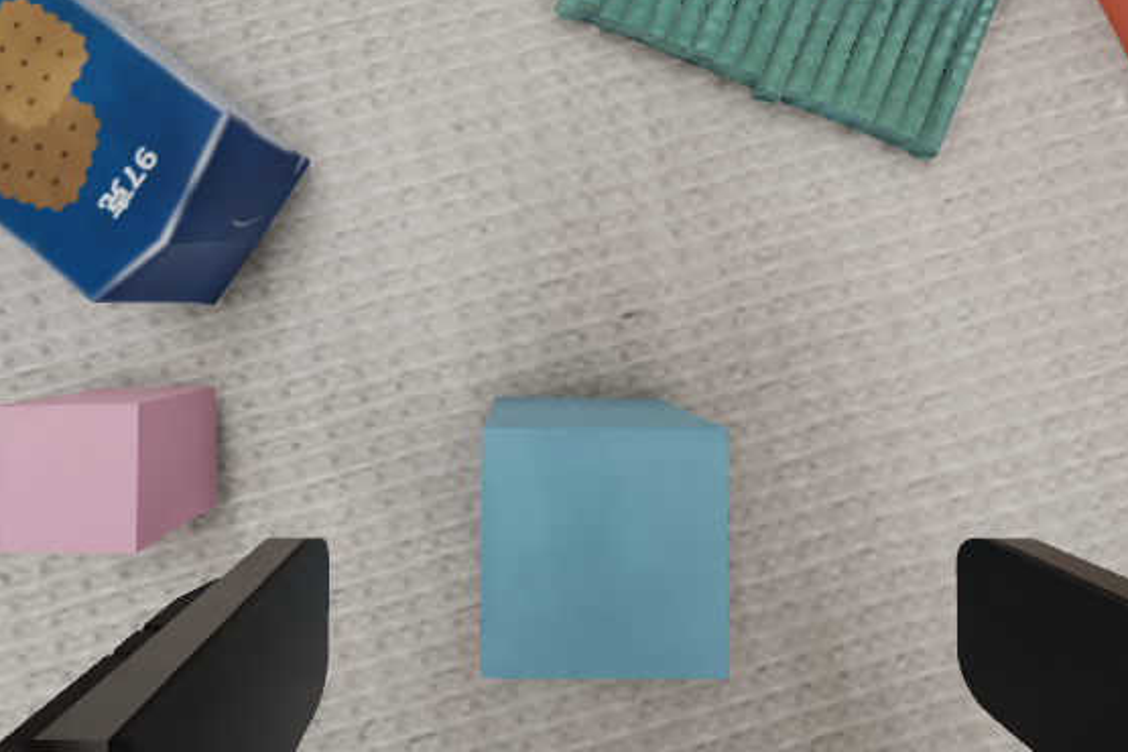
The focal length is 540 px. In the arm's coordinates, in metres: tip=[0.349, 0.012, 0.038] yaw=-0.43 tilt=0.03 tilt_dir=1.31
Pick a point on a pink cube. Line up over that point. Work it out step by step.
Pink cube: at (68, 452)
Going straight down, the gripper lands at: (602, 516)
Offset right in the picture ≈ -0.123 m
Offset up in the picture ≈ 0.010 m
Picture right, in the arm's axes = (cos(yaw), sin(yaw)) = (cos(-0.43), sin(-0.43)) = (0.909, -0.417)
Picture up, in the arm's axes = (-sin(yaw), cos(yaw)) = (0.417, 0.909)
Move = offset right × picture right + offset up × picture up = -0.123 × (0.909, -0.417) + 0.010 × (0.417, 0.909) = (-0.108, 0.060) m
Goal = tip + move = (0.349, 0.012) + (-0.108, 0.060) = (0.241, 0.072) m
Distance to move = √((-0.108)² + 0.060²) = 0.124 m
Lined up already (within 0.02 m)? 0.124 ≥ 0.02, so no
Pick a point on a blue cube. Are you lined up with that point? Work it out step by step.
Blue cube: at (592, 561)
Going straight down, the gripper lands at: (602, 516)
Offset right in the picture ≈ -0.002 m
Offset up in the picture ≈ -0.010 m
Picture right, in the arm's axes = (cos(yaw), sin(yaw)) = (cos(-0.43), sin(-0.43)) = (0.909, -0.417)
Picture up, in the arm's axes = (-sin(yaw), cos(yaw)) = (0.417, 0.909)
Move = offset right × picture right + offset up × picture up = -0.002 × (0.909, -0.417) + (-0.010) × (0.417, 0.909) = (-0.006, -0.008) m
Goal = tip + move = (0.349, 0.012) + (-0.006, -0.008) = (0.343, 0.004) m
Distance to move = √((-0.006)² + (-0.008)²) = 0.010 m
Lined up (within 0.02 m)? 0.010 < 0.02, so yes
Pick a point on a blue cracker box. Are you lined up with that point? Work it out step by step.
Blue cracker box: at (98, 167)
Going straight down, the gripper lands at: (602, 516)
Offset right in the picture ≈ -0.112 m
Offset up in the picture ≈ 0.075 m
Picture right, in the arm's axes = (cos(yaw), sin(yaw)) = (cos(-0.43), sin(-0.43)) = (0.909, -0.417)
Picture up, in the arm's axes = (-sin(yaw), cos(yaw)) = (0.417, 0.909)
Move = offset right × picture right + offset up × picture up = -0.112 × (0.909, -0.417) + 0.075 × (0.417, 0.909) = (-0.071, 0.115) m
Goal = tip + move = (0.349, 0.012) + (-0.071, 0.115) = (0.278, 0.127) m
Distance to move = √((-0.071)² + 0.115²) = 0.135 m
Lined up (within 0.02 m)? 0.135 ≥ 0.02, so no
